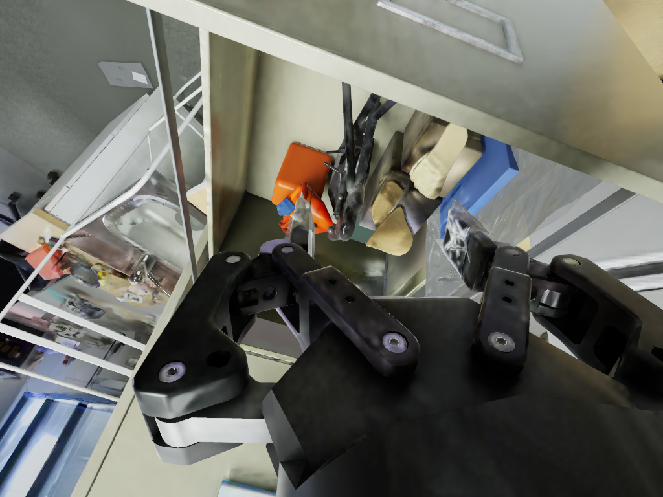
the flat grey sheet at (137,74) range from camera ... 168.0 centimetres.
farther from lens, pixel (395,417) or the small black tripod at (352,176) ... The small black tripod at (352,176).
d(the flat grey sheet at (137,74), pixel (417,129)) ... 179.6 centimetres.
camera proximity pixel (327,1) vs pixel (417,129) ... Pixel (327,1).
